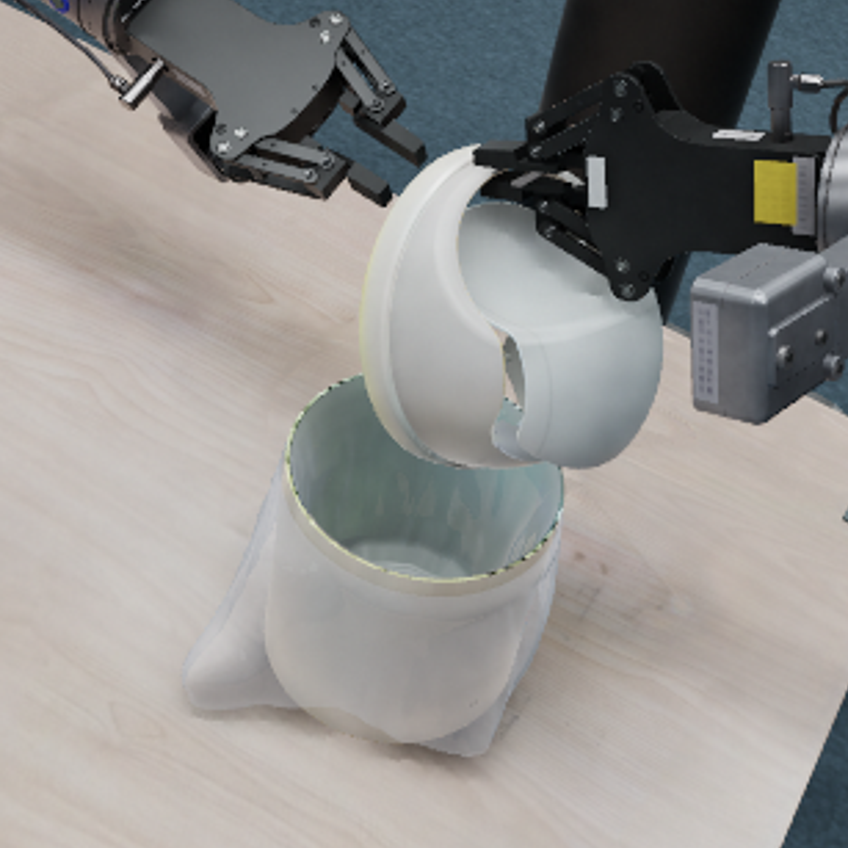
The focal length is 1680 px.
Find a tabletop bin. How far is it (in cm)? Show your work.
Location: (415, 644)
Endpoints: (254, 528), (532, 656)
Apparent size = sqrt((532 - 254)^2 + (656 - 528)^2) = 306 px
True size ≈ 14.4 cm
Distance = focal length * true size / apparent size = 1680 * 14.4 / 306 = 79.1 cm
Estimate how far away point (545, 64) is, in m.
2.278
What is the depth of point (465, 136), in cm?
212.9
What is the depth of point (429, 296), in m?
0.637
